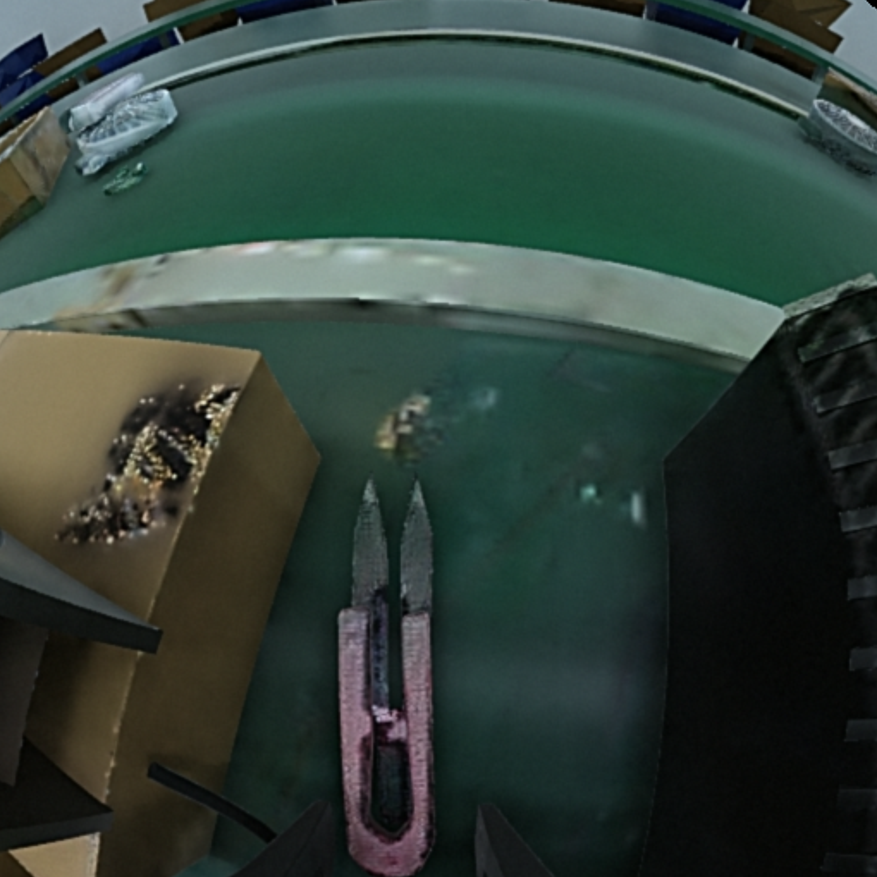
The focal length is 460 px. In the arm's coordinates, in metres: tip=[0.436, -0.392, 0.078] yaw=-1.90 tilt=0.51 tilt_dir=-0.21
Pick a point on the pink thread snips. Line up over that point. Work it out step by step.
Pink thread snips: at (361, 668)
Going straight down, the gripper lands at: (408, 810)
Gap right in the image ≈ -0.011 m
Gap up in the image ≈ 0.035 m
Image right, in the arm's axes = (cos(yaw), sin(yaw)) = (cos(-1.90), sin(-1.90)) = (-0.323, -0.946)
Image up, in the arm's axes = (-sin(yaw), cos(yaw)) = (0.946, -0.323)
Move = gap right × image right + gap up × image up = -0.011 × (-0.323, -0.946) + 0.035 × (0.946, -0.323) = (0.037, -0.001) m
Goal = tip + move = (0.436, -0.392) + (0.037, -0.001) = (0.473, -0.393) m
Distance to move = √(0.037² + (-0.001)²) = 0.037 m
Lined up before moving (within 0.02 m)? 0.037 ≥ 0.02, so no
